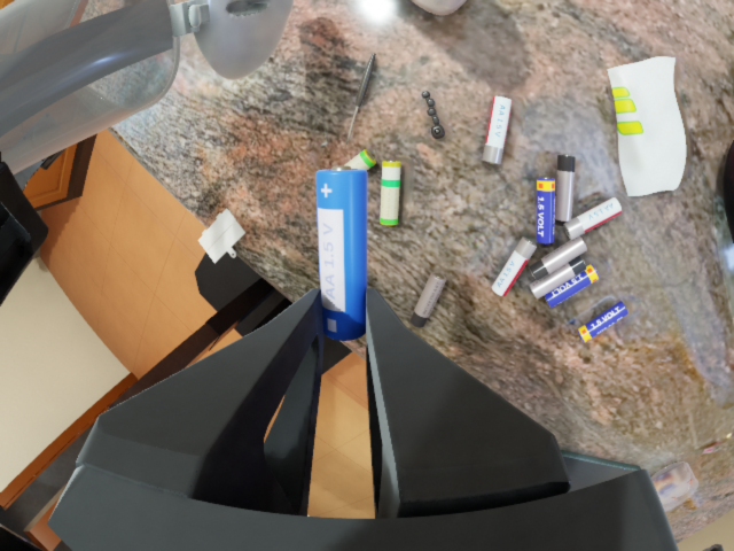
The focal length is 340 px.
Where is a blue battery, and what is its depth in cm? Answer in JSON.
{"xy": [333, 193], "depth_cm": 8.6}
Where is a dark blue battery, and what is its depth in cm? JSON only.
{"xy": [543, 194], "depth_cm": 22.2}
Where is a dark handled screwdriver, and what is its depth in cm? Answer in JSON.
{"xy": [369, 72], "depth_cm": 22.6}
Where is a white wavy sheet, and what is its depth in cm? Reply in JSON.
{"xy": [651, 113], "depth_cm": 17.6}
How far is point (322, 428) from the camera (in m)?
1.691
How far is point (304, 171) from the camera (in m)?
0.276
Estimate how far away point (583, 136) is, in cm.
20.8
